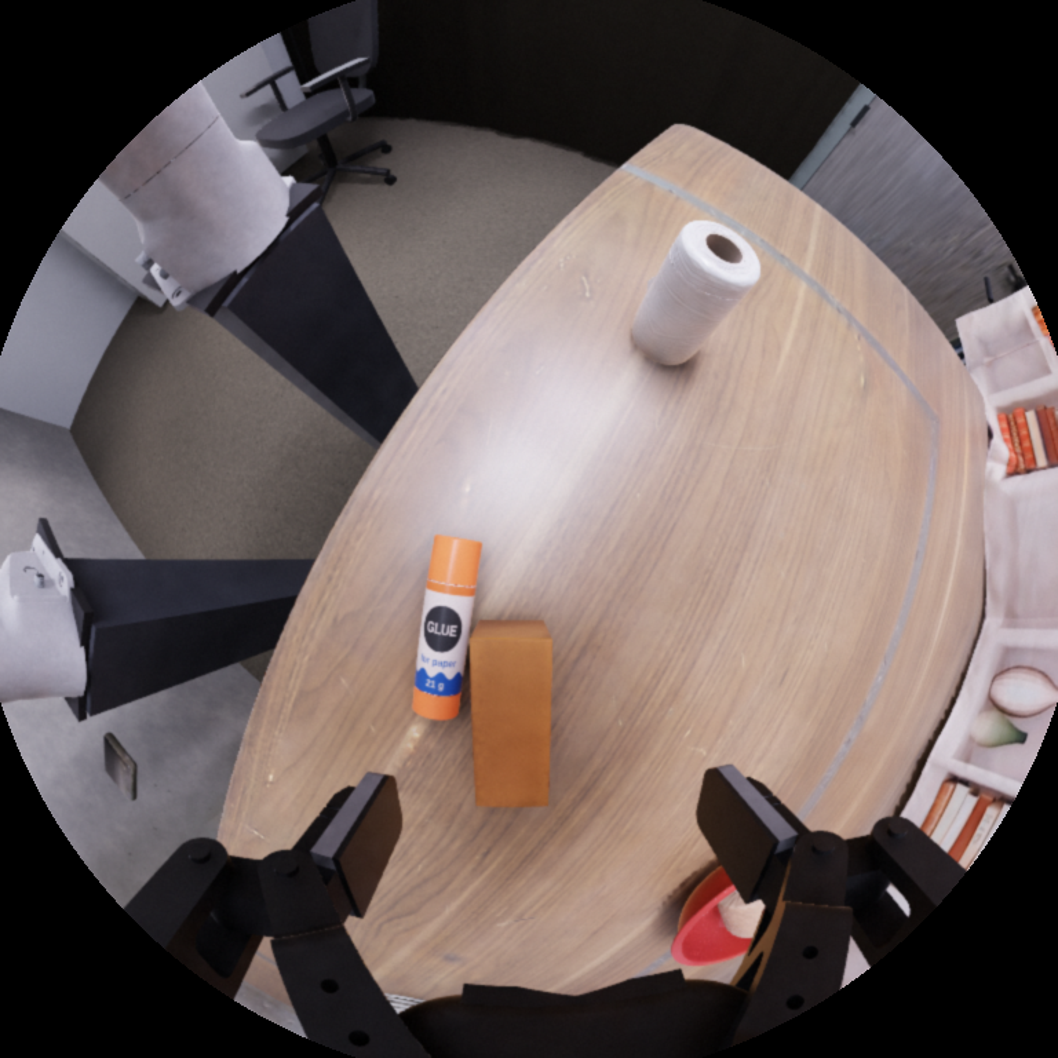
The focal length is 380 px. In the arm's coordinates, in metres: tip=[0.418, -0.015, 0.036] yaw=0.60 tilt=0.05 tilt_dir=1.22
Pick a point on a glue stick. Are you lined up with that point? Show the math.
Glue stick: at (448, 663)
Spot straight below the gripper: (534, 697)
Error right in the image ≈ -0.045 m
Error up in the image ≈ 0.009 m
Image right, in the arm's axes = (cos(yaw), sin(yaw)) = (cos(0.60), sin(0.60)) = (0.825, 0.565)
Image up, in the arm's axes = (-sin(yaw), cos(yaw)) = (-0.565, 0.825)
Move = error right * image right + error up * image up = -0.045 * (0.825, 0.565) + 0.009 * (-0.565, 0.825) = (-0.042, -0.018) m
Target = tip + move = (0.418, -0.015) + (-0.042, -0.018) = (0.376, -0.033) m
Distance to move = sqrt((-0.042)^2 + (-0.018)^2) = 0.046 m
Lined up (within 0.02 m)? 0.046 >= 0.02, so no
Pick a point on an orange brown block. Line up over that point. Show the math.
Orange brown block: at (514, 675)
Spot straight below the gripper: (534, 697)
Error right in the image ≈ -0.009 m
Error up in the image ≈ 0.011 m
Image right, in the arm's axes = (cos(yaw), sin(yaw)) = (cos(0.60), sin(0.60)) = (0.825, 0.565)
Image up, in the arm's axes = (-sin(yaw), cos(yaw)) = (-0.565, 0.825)
Move = error right * image right + error up * image up = -0.009 * (0.825, 0.565) + 0.011 * (-0.565, 0.825) = (-0.014, 0.004) m
Target = tip + move = (0.418, -0.015) + (-0.014, 0.004) = (0.404, -0.011) m
Distance to move = sqrt((-0.014)^2 + 0.004^2) = 0.015 m
Lined up before moving (within 0.02 m)? 0.015 < 0.02, so yes
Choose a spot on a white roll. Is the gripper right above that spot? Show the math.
White roll: at (668, 306)
Spot straight below the gripper: (534, 697)
Error right in the image ≈ 0.076 m
Error up in the image ≈ 0.209 m
Image right, in the arm's axes = (cos(yaw), sin(yaw)) = (cos(0.60), sin(0.60)) = (0.825, 0.565)
Image up, in the arm's axes = (-sin(yaw), cos(yaw)) = (-0.565, 0.825)
Move = error right * image right + error up * image up = 0.076 * (0.825, 0.565) + 0.209 * (-0.565, 0.825) = (-0.055, 0.215) m
Target = tip + move = (0.418, -0.015) + (-0.055, 0.215) = (0.363, 0.200) m
Distance to move = sqrt((-0.055)^2 + 0.215^2) = 0.222 m
Lined up (within 0.02 m)? 0.222 >= 0.02, so no
